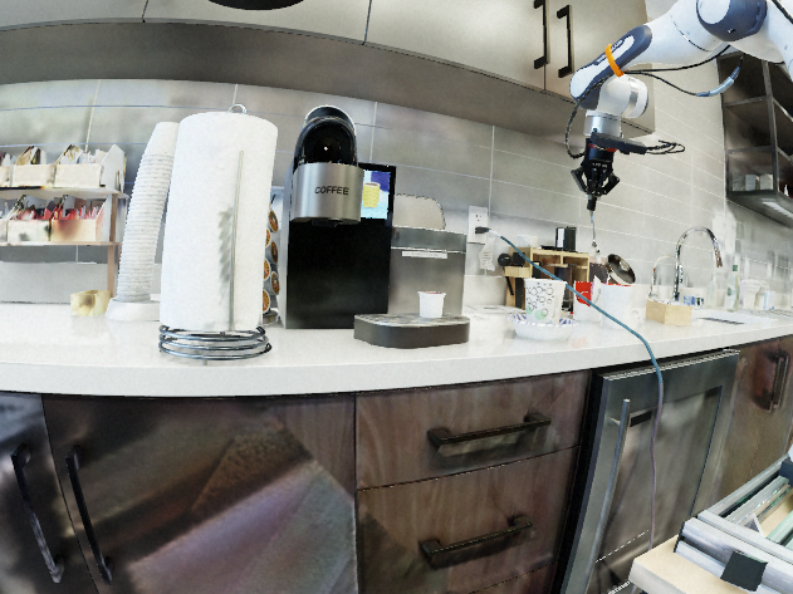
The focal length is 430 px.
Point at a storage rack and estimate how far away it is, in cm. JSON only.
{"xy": [71, 178], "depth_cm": 63.8}
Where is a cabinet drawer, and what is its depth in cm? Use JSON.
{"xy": [475, 433], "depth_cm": 64.3}
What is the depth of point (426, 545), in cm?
65.4
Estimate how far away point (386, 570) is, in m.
0.635
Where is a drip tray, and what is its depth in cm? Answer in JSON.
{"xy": [415, 337], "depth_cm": 68.3}
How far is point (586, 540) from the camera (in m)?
0.788
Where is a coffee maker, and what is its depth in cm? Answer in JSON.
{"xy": [339, 231], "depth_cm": 80.0}
